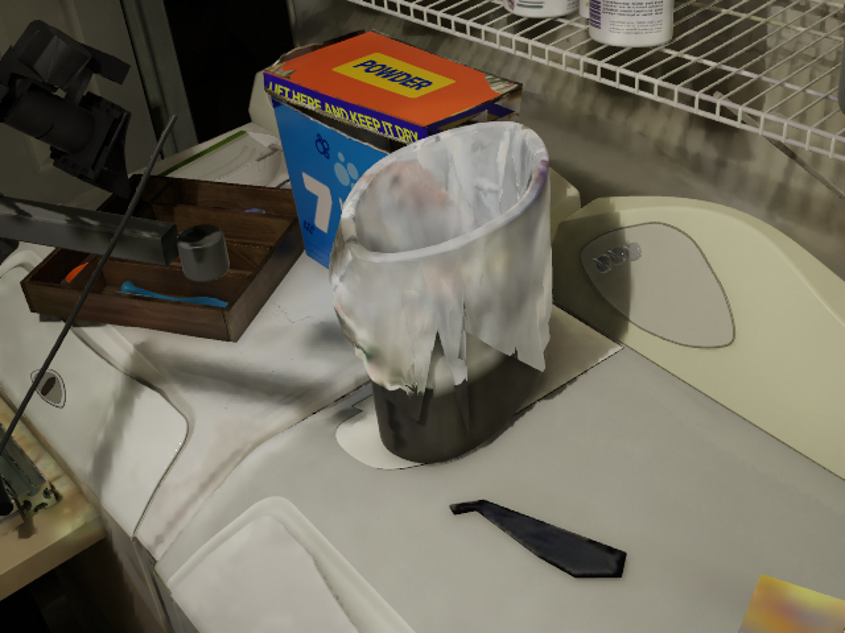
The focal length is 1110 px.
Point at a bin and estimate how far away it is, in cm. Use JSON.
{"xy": [424, 309], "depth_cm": 104.7}
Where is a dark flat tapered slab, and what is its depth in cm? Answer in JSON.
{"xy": [543, 543], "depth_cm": 106.9}
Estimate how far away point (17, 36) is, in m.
2.690
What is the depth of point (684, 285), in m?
1.239
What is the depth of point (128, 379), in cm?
137.6
